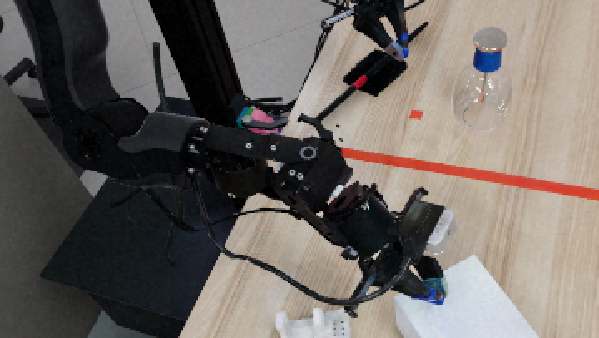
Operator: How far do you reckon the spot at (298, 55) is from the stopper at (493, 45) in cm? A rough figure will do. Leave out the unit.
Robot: 147
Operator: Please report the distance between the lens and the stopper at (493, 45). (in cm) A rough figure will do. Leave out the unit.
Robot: 83
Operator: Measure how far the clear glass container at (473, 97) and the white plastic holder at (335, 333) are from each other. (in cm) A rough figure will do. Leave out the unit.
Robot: 39
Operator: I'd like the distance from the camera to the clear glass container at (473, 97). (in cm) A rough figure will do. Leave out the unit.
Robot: 89
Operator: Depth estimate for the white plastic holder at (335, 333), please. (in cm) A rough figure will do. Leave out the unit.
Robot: 77
